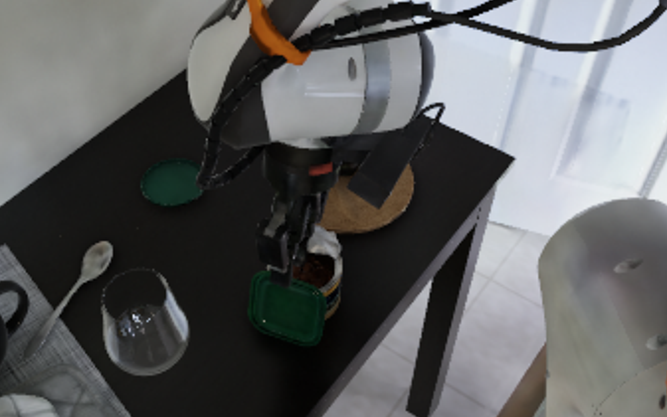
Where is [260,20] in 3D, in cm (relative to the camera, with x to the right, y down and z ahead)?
(-4.3, -11.1, 46.6)

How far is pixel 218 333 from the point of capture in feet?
2.950

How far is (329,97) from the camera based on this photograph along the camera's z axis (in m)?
0.553

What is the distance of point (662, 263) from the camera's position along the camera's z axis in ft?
1.416

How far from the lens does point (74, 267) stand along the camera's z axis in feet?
3.136

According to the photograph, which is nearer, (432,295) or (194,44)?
(194,44)

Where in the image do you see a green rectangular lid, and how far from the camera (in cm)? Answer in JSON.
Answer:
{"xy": [295, 325], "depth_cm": 88.0}

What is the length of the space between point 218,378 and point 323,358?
0.388 ft

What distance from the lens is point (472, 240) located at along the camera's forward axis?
3.847 feet

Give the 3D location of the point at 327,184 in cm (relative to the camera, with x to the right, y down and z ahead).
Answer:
(-0.6, -2.2, 73.4)

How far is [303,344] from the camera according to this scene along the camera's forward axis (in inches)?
34.90

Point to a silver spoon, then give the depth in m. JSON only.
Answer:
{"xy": [92, 265], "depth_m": 0.955}

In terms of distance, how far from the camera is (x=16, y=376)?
0.854 meters

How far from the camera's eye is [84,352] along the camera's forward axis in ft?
2.874

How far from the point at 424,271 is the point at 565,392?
493 mm

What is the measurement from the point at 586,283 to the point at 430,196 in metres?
0.604

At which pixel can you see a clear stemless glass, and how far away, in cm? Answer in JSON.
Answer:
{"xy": [135, 307], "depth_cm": 87.9}

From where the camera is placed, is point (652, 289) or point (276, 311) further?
point (276, 311)

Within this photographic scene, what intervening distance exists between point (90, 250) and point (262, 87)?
1.714ft

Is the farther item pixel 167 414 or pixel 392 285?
pixel 392 285
